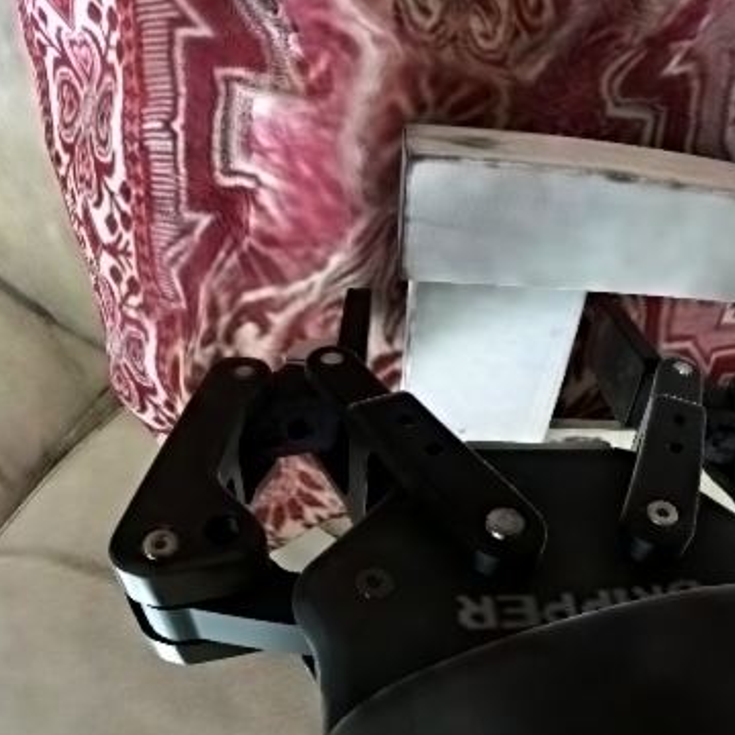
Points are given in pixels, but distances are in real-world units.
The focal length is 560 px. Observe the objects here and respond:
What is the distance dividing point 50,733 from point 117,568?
0.251 m

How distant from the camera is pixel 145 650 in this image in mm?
267

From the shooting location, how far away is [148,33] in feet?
0.376

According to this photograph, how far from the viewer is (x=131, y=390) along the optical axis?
0.213 metres

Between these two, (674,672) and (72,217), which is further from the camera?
(72,217)

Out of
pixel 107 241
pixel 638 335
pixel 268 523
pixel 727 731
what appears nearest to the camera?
pixel 727 731

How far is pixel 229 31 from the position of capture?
0.119 meters

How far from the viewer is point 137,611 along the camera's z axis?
0.081 metres

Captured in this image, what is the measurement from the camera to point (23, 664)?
9.70 inches

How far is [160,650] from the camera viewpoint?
8.2 cm

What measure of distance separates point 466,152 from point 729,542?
9.3 cm

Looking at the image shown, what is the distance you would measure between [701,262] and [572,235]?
36mm

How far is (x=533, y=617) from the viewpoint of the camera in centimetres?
6.9

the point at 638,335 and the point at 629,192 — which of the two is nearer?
the point at 629,192

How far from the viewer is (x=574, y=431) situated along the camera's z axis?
6.85 inches

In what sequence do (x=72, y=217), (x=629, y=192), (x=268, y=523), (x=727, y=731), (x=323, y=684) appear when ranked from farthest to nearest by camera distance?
(x=268, y=523) > (x=72, y=217) > (x=629, y=192) > (x=323, y=684) > (x=727, y=731)

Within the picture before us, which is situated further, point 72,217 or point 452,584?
point 72,217

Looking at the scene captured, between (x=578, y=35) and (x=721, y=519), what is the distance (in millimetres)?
140

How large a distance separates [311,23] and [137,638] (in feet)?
1.003

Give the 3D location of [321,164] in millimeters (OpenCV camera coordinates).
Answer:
(-13, -54, 142)

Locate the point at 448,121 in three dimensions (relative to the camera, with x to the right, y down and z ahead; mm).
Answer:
(22, -67, 141)

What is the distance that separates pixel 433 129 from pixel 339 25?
0.116 feet

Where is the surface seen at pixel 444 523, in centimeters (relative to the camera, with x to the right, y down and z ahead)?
(1.1, 2.3, 8.0)
